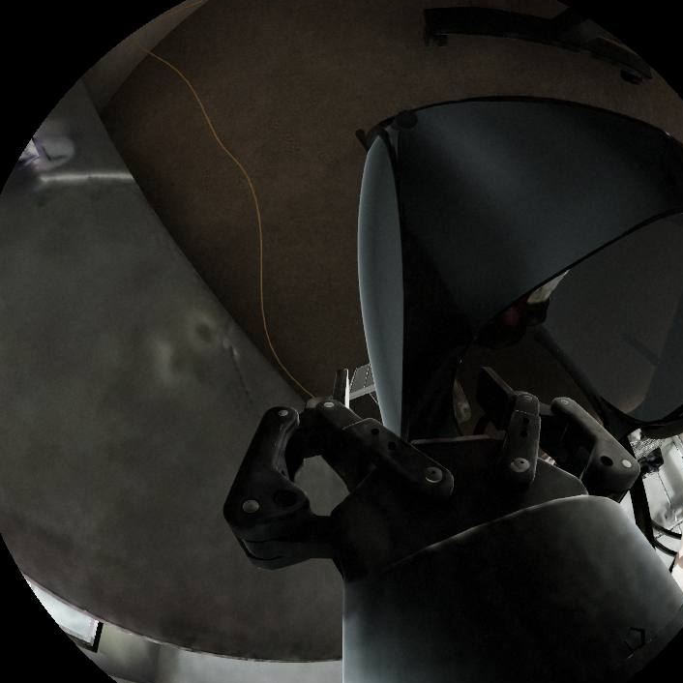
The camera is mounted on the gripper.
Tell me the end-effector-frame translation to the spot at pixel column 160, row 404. left by 13.6in / down by 4.7in / forward by 6.2in
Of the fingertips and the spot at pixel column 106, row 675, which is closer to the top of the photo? the fingertips
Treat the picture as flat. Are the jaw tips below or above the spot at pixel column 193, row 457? above
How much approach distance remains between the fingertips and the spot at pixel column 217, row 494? 4.7in
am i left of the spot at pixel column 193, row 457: no
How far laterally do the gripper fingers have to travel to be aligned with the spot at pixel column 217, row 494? left by 10.5in
